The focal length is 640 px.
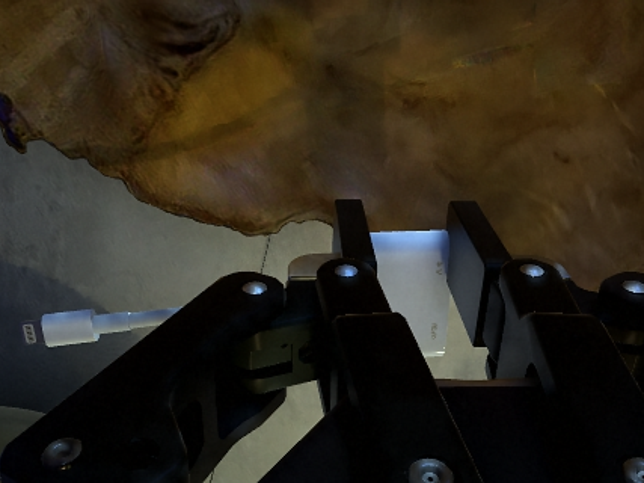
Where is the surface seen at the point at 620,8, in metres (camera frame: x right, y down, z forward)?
(0.103, -0.081, 0.223)

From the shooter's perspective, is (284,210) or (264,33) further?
(284,210)

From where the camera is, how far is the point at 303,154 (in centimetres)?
22.3

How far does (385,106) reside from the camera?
22.7 centimetres

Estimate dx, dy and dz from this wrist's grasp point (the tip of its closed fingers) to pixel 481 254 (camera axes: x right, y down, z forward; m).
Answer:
(0.013, 0.005, -0.033)

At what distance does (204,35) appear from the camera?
0.628 ft

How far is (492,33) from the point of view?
223 millimetres

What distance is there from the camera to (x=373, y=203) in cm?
21.9

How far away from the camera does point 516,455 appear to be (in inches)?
3.43

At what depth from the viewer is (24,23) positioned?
194 mm

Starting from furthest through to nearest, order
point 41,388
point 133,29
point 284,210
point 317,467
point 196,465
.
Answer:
point 41,388 > point 284,210 > point 133,29 > point 196,465 > point 317,467

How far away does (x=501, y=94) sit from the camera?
0.758ft

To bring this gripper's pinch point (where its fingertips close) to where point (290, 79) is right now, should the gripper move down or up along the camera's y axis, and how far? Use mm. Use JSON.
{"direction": "up", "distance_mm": 52}

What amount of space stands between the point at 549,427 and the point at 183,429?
0.194 ft

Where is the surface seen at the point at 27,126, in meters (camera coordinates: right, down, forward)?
(-0.091, -0.036, 0.199)

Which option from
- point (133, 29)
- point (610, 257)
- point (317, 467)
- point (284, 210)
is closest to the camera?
point (317, 467)

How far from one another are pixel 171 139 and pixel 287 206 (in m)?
0.044

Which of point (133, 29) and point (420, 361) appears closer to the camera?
point (420, 361)

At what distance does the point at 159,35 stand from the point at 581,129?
0.151 metres

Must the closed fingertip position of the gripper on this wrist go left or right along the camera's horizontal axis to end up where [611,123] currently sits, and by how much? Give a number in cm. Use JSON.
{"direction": "right", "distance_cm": 8.4}

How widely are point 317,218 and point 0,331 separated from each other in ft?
0.541

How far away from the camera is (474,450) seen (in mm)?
88

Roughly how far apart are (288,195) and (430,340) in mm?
73

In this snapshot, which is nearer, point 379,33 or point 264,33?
point 264,33

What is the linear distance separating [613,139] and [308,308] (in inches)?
6.44

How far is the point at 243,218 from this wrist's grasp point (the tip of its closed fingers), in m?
0.065

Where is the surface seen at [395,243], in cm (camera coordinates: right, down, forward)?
(1.9, 0.1, 16.7)
